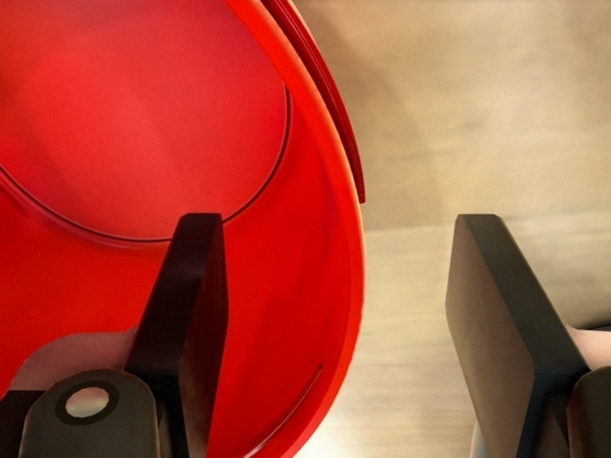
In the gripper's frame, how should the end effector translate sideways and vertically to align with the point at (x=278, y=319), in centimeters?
left by 1.2, down by 3.8
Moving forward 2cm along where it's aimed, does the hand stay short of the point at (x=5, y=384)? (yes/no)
yes
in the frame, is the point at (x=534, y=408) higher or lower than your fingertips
lower
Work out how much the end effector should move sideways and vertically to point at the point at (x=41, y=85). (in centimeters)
left by 7.7, up by 0.6
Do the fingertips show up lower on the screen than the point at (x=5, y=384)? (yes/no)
no
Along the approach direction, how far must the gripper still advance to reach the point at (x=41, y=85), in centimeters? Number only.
8.0
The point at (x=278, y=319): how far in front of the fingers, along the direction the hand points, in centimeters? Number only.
3.4
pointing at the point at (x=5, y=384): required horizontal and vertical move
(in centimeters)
left by 8.4, down by 5.9
